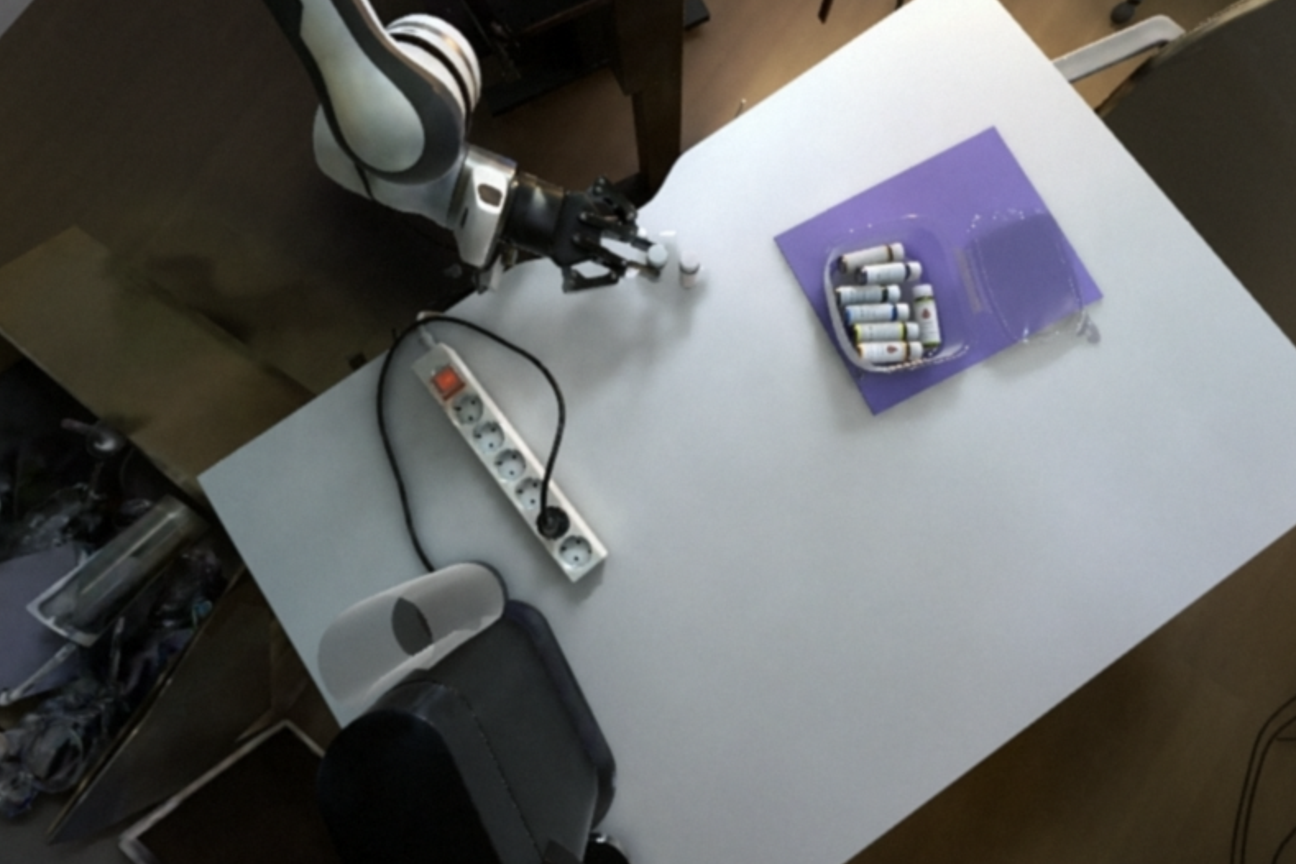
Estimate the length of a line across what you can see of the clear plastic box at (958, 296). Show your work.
True span ~ 15.6 cm
Edge pixels: (945, 226), (970, 356)
Span in pixels = sqrt((970 - 945)**2 + (356 - 226)**2) = 132 px
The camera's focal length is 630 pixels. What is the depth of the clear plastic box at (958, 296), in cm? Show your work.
Depth = focal length * true span / span in pixels = 630 * 15.6 / 132 = 74.5 cm
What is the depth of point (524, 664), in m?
0.676
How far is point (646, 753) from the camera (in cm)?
73.1
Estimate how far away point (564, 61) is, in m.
1.597
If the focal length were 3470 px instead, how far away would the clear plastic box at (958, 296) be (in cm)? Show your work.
Depth = focal length * true span / span in pixels = 3470 * 15.6 / 132 = 410.1 cm
